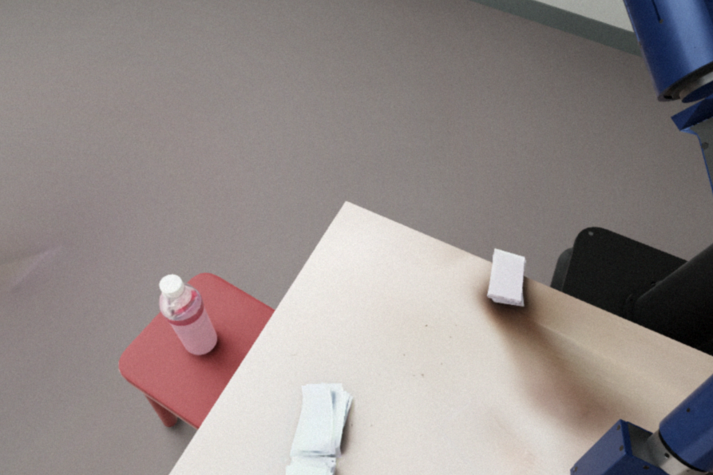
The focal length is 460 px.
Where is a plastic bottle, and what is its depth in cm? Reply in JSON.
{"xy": [196, 318], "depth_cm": 77.9}
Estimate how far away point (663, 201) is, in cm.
180.2
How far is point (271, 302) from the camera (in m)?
1.468
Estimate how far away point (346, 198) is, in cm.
169.8
